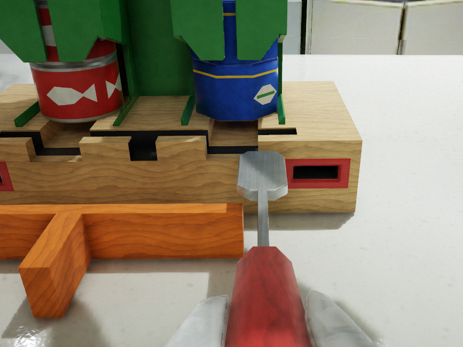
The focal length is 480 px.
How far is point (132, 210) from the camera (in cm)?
25.0
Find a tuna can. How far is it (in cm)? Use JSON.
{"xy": [65, 103], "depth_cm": 29.9}
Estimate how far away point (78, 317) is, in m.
0.23
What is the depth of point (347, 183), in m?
0.29
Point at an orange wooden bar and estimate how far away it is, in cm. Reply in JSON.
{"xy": [34, 237], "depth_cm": 25.6}
